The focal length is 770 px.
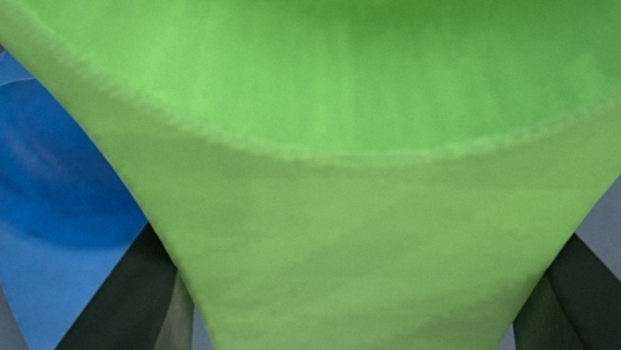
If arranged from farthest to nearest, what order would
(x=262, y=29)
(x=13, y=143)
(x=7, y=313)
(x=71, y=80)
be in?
(x=7, y=313)
(x=13, y=143)
(x=262, y=29)
(x=71, y=80)

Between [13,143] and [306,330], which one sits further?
[13,143]

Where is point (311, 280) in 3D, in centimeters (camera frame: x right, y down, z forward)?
(0.0, 1.1, 8.2)

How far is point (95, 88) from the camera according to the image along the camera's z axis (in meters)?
0.07

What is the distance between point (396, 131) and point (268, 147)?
0.01 m

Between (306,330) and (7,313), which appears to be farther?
(7,313)

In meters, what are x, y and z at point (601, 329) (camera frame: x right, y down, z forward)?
(0.028, 0.015, 0.073)

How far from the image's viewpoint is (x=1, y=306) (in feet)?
0.73

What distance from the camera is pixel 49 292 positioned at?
188 mm

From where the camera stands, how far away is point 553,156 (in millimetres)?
71

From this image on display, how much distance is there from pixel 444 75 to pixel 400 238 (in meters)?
0.02

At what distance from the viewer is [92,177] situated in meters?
0.19

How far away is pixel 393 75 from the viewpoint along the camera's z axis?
82 millimetres

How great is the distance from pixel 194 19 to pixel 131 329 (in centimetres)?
3.3

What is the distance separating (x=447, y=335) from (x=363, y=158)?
2.8cm

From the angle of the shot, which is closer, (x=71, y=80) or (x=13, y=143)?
(x=71, y=80)

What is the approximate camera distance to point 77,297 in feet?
0.62

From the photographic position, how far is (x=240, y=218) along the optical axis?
0.248 feet

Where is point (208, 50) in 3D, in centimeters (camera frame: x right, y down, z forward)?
(-1.1, -1.3, 7.9)

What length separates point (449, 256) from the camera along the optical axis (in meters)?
0.08

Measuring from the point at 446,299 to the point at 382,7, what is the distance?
37 mm

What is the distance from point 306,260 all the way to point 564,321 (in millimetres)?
26

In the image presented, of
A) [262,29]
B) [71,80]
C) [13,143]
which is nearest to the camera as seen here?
[71,80]
